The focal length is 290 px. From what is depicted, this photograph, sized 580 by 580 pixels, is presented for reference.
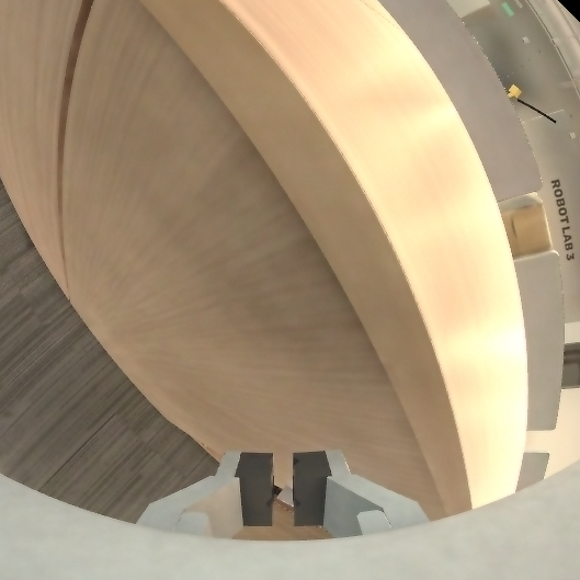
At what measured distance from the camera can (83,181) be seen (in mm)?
139

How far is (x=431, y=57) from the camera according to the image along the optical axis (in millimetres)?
692

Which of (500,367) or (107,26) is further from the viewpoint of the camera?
(500,367)

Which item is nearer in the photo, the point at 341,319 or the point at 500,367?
the point at 341,319

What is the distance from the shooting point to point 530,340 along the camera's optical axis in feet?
3.368

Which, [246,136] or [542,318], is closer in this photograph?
[246,136]

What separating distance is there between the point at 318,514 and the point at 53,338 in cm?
88.0

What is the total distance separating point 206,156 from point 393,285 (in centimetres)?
6.3

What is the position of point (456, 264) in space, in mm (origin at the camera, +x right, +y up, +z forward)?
(60, 10, 93)

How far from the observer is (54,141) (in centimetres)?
13.2

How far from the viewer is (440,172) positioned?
10.7 cm

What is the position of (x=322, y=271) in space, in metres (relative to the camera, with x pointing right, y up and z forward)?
(0.009, 0.005, 0.079)

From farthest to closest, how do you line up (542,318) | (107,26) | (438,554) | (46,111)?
(542,318) > (46,111) > (107,26) > (438,554)

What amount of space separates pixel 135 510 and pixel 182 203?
102.2 cm

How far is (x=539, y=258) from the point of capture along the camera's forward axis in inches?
33.25

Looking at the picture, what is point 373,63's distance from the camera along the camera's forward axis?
91 millimetres

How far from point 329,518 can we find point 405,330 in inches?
2.08

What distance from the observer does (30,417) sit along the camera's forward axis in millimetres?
519

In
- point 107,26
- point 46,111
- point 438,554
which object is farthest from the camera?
point 46,111

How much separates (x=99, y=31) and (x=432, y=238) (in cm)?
14.1

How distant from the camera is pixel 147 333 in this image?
238mm

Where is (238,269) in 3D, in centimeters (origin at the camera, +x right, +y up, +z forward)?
(-1.8, 0.7, 10.1)

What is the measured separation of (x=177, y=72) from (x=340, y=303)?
3.26 inches
